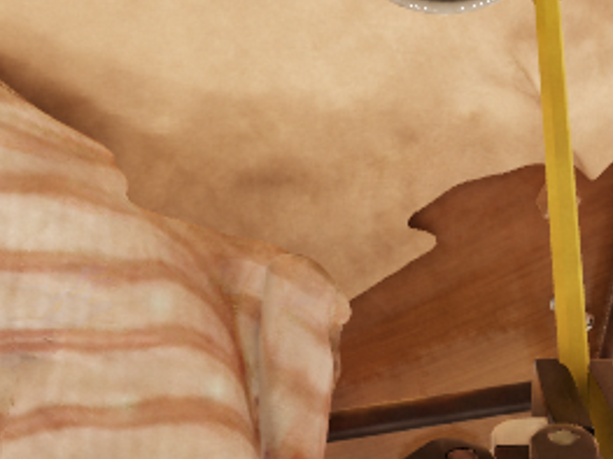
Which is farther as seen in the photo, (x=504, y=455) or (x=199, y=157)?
(x=199, y=157)

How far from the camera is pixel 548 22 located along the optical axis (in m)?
0.190

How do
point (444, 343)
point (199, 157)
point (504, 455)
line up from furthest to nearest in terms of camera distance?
point (444, 343), point (199, 157), point (504, 455)

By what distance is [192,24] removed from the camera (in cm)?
33.5

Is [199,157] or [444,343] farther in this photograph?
[444,343]

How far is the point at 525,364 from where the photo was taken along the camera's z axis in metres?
0.503

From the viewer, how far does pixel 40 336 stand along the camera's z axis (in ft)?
0.862

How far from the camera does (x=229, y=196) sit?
388 millimetres

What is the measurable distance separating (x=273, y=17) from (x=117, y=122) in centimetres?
8.5

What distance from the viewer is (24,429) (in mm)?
242

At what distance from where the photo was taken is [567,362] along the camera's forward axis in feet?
0.494

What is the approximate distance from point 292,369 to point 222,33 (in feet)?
0.488

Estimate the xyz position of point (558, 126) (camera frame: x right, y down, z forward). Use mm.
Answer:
(62, -25, 176)

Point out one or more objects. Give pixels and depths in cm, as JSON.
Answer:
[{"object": "yellow pencil", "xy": [565, 248], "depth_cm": 16.2}]

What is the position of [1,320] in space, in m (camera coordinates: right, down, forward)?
(-0.100, 0.033, 0.266)

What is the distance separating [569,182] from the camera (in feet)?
0.555

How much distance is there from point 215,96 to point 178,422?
0.536 feet

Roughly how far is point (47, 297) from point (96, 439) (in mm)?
54
